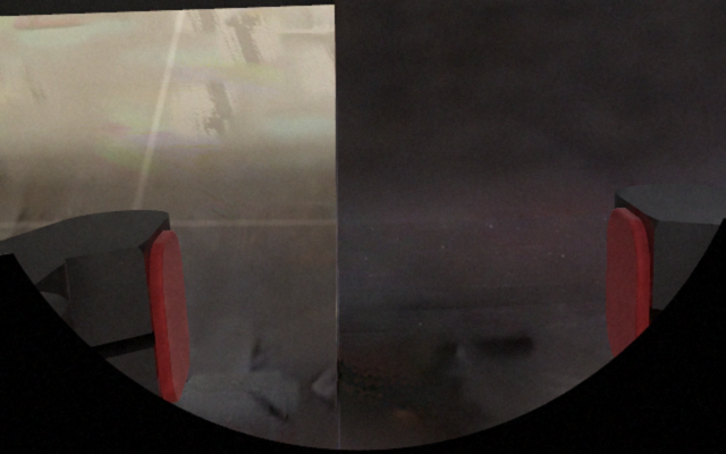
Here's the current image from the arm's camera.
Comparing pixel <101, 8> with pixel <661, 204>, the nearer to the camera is pixel <661, 204>.
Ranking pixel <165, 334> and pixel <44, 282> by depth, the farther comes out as pixel <165, 334>.
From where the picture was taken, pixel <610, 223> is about 17.6 cm away.
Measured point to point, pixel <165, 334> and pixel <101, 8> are 68.6 cm apart.
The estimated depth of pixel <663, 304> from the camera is 15.0 cm.
